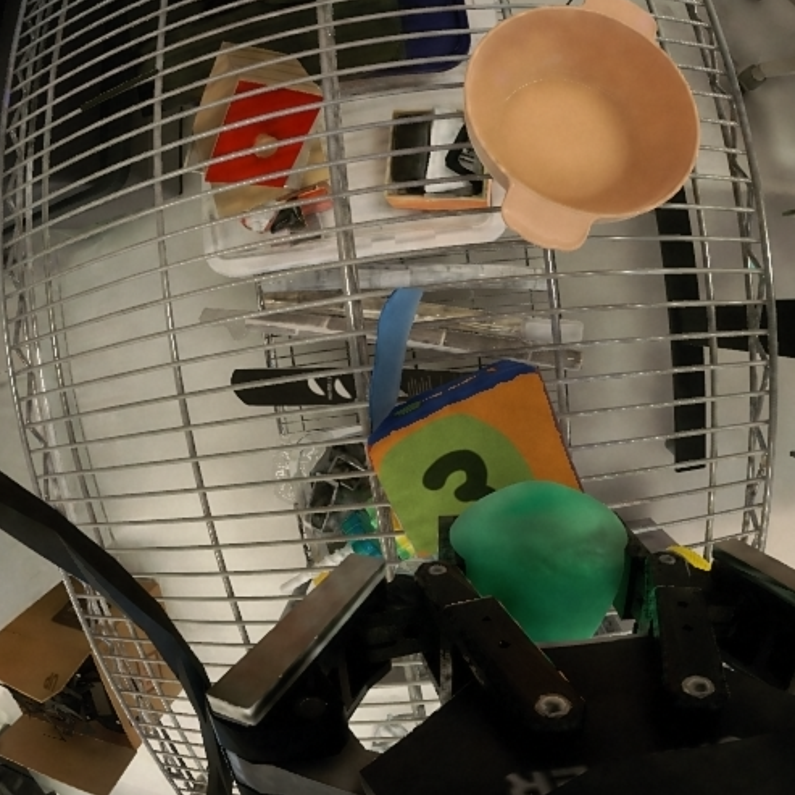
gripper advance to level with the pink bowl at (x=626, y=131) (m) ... 0.107
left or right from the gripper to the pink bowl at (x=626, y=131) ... right
